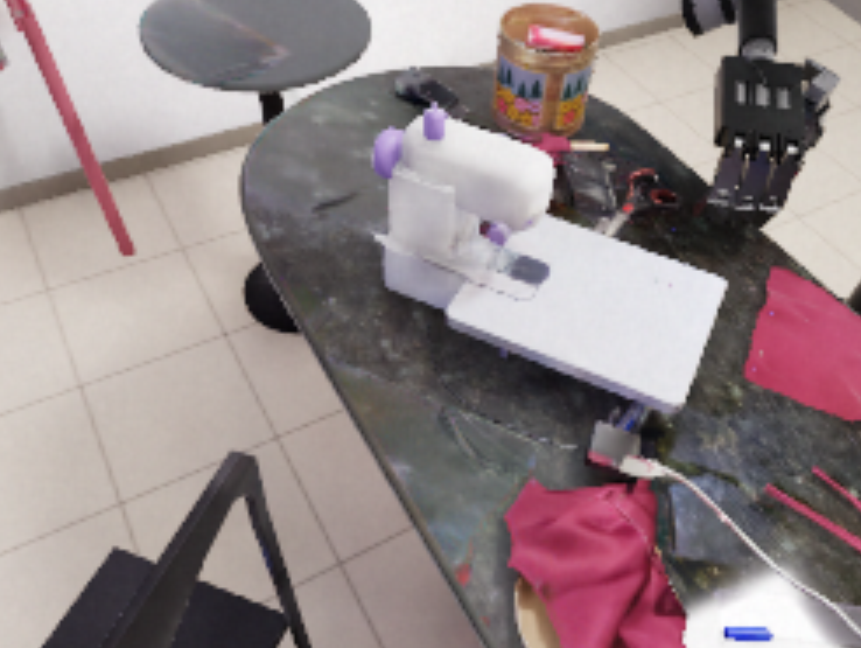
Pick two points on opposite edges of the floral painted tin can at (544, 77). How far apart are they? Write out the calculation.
True size ≈ 20.3 cm
Endpoints: (538, 139), (552, 3)
Size in pixels = √((552 − 538)² + (139 − 3)²) = 137 px
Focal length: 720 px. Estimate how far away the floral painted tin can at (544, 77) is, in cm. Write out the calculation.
Distance from the camera = focal length × true size / size in pixels = 720 × 20.3 / 137 = 106.7 cm
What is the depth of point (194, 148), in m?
2.252
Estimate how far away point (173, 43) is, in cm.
132.4
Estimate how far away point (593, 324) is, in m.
0.784
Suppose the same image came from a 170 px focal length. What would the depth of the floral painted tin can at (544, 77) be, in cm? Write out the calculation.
Distance from the camera = focal length × true size / size in pixels = 170 × 20.3 / 137 = 25.2 cm
